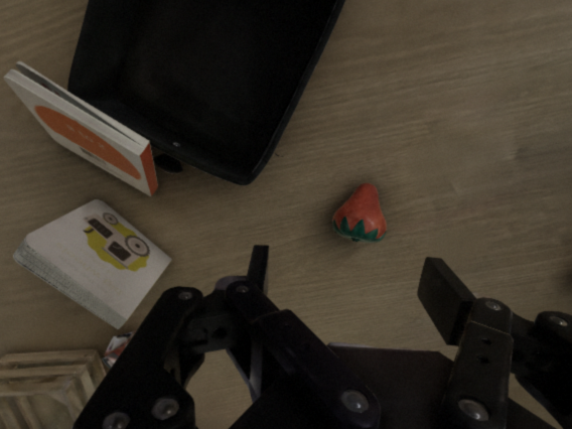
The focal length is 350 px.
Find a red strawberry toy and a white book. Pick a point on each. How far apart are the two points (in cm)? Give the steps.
Red strawberry toy: at (350, 223), depth ~ 27.9 cm
White book: at (88, 264), depth ~ 25.8 cm
Gap across the image ~ 20.3 cm
Depth gap = 27.9 - 25.8 = 2.1 cm
Total distance = sqrt(gap across the image**2 + depth gap**2) = sqrt(20.3**2 + 2.1**2) = 20.4 cm
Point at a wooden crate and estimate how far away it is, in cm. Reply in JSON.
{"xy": [75, 380], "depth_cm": 35.4}
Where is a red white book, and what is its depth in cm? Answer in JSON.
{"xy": [56, 116], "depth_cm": 22.5}
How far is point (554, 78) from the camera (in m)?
0.270
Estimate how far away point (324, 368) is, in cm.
8.2
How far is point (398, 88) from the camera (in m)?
0.277
